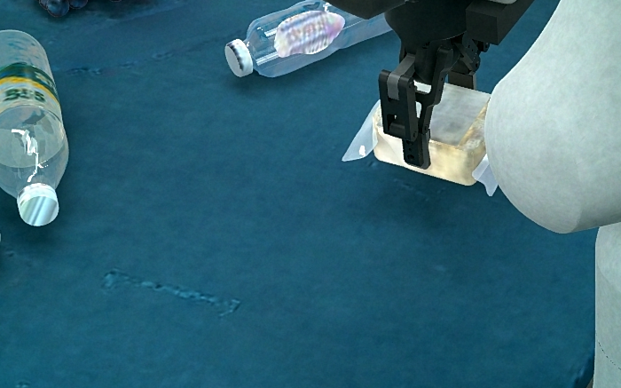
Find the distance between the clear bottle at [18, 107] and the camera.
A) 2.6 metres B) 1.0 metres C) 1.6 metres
C)
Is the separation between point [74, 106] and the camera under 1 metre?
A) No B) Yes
A)
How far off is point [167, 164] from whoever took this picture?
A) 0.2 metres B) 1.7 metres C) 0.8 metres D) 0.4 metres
B)
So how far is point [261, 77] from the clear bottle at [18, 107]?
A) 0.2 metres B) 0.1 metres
A)
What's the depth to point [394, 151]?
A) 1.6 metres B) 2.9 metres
A)
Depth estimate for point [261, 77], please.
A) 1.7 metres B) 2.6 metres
A)
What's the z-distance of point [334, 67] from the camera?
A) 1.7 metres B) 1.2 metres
A)
